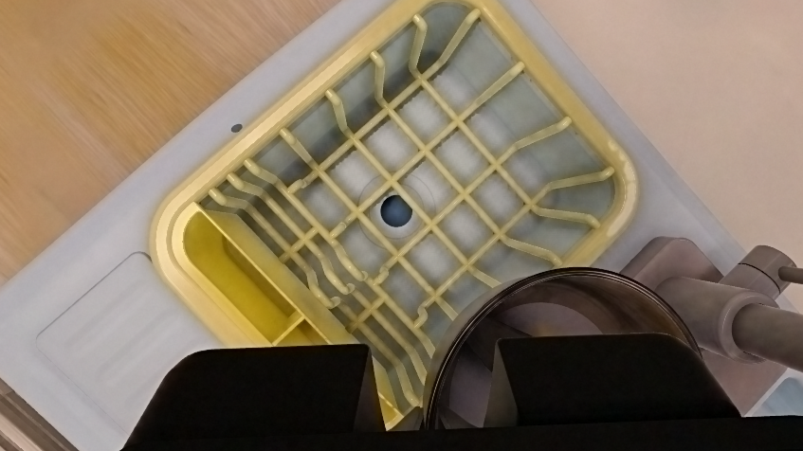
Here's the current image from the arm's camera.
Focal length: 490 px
Say how far the tool tip is from the yellow dish rack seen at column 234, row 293. Tell me briefly. Looks like 110 mm.
